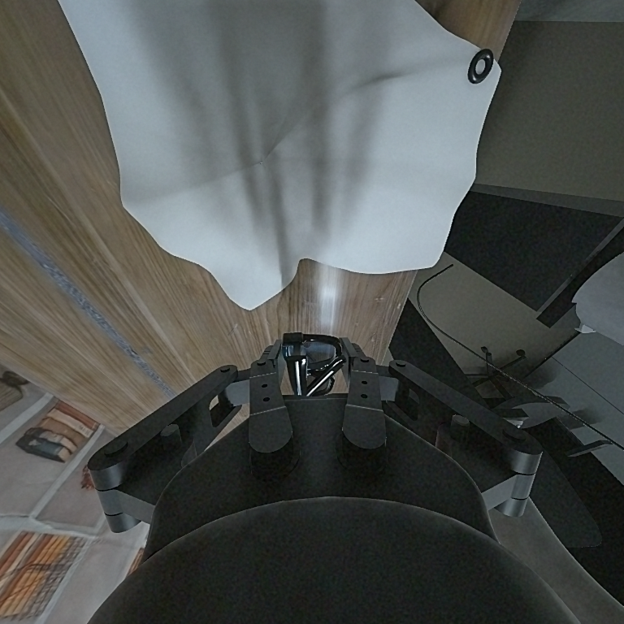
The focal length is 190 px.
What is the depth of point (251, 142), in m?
0.140
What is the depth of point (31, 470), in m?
0.411
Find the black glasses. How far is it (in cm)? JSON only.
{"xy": [328, 353], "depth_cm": 14.5}
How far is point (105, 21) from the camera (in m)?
0.112
